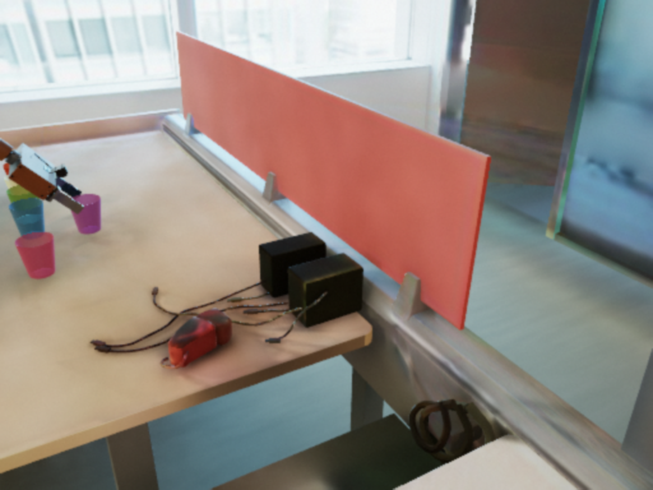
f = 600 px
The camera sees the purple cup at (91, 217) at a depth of 1.46 metres.
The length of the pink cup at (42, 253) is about 0.11 metres.
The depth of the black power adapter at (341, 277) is 1.12 metres.
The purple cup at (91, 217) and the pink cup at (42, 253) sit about 0.22 metres from each other.
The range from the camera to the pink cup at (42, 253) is 1.26 metres.
